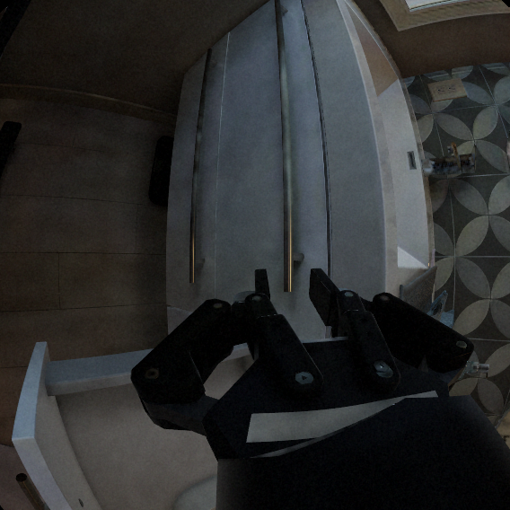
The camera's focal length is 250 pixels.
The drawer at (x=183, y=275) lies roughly 0.44 meters from the fingertips.
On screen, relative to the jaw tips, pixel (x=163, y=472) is lower.
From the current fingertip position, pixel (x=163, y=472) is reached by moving 0.18 meters to the left, 0.37 meters down and 0.02 meters forward.
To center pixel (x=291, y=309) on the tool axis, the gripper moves 0.03 meters to the right and 0.11 meters down.
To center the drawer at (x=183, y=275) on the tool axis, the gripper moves 0.17 meters to the left and 0.16 meters down.
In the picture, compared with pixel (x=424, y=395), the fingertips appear higher.
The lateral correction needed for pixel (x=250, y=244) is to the left.
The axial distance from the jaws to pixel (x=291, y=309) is 0.14 meters.
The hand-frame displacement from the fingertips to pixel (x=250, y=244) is 0.02 meters to the left, 0.04 meters down and 0.23 meters forward.
